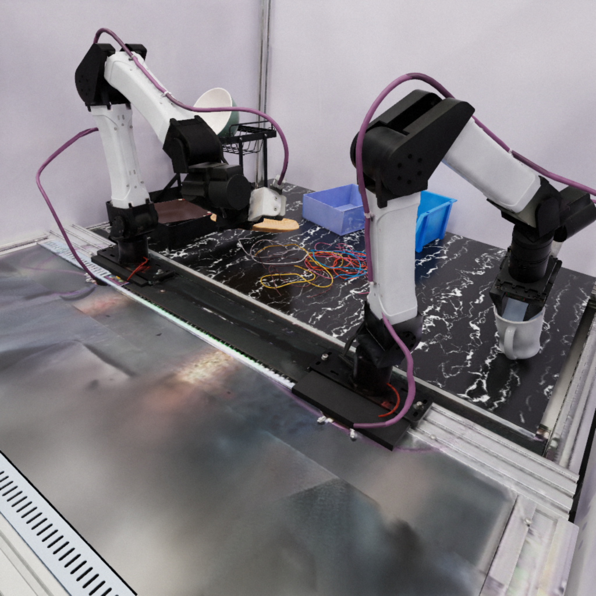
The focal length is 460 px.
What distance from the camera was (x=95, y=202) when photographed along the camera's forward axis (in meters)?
1.274

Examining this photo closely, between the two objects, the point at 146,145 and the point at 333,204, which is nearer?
the point at 146,145

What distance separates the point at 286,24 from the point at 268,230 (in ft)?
2.849

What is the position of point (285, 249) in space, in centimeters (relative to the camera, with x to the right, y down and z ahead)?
(-3.3, -12.7, 121.4)

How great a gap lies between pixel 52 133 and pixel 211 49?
1.819 feet

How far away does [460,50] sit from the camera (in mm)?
1226

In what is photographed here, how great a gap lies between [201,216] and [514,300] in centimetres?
82.3

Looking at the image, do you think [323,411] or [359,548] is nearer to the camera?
[359,548]

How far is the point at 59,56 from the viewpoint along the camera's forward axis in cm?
106.9

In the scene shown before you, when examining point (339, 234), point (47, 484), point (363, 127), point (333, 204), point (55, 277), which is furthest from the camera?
point (333, 204)

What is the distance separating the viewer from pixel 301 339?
871 mm

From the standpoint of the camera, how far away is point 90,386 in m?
0.718

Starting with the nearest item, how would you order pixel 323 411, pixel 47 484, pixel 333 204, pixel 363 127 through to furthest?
pixel 363 127, pixel 47 484, pixel 323 411, pixel 333 204

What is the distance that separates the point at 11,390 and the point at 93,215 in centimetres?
70.5

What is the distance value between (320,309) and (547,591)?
0.598 m

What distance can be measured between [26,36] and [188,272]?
0.607 meters

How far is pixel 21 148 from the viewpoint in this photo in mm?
1076

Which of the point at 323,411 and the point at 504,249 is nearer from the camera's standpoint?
the point at 323,411

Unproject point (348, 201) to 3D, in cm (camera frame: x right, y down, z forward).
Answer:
(16.7, -31.9, 153.7)

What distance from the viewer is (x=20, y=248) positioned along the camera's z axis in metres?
1.093

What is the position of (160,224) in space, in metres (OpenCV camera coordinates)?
(-0.332, -0.177, 1.120)

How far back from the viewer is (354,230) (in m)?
1.346

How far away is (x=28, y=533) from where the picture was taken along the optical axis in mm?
516
